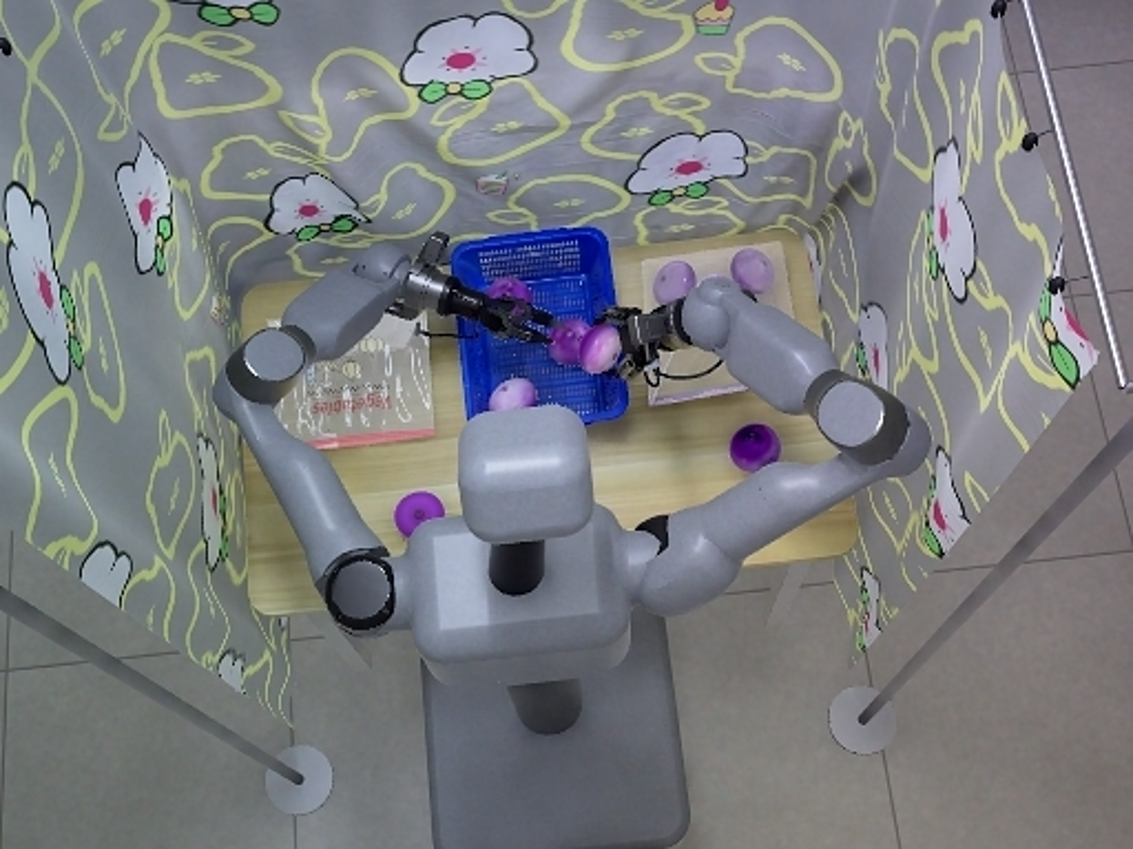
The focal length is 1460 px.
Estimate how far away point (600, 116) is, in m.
2.189
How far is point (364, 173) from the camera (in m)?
2.198
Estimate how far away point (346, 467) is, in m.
2.424
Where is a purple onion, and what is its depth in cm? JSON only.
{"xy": [598, 346], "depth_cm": 224.0}
